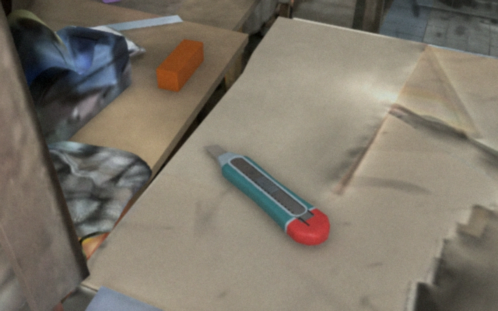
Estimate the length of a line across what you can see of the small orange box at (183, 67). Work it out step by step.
Physical size ≈ 4.1 cm
Endpoints: (168, 55), (192, 74)
Size in pixels = √((192 − 168)² + (74 − 55)²) = 31 px
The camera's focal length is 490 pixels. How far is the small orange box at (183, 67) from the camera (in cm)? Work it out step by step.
Depth = focal length × physical size ÷ size in pixels = 490 × 4.1 ÷ 31 = 64.8 cm
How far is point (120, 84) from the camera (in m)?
0.642
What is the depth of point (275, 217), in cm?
43.2
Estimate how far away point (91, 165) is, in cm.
48.1
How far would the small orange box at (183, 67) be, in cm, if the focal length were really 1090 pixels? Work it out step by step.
Depth = focal length × physical size ÷ size in pixels = 1090 × 4.1 ÷ 31 = 144.2 cm
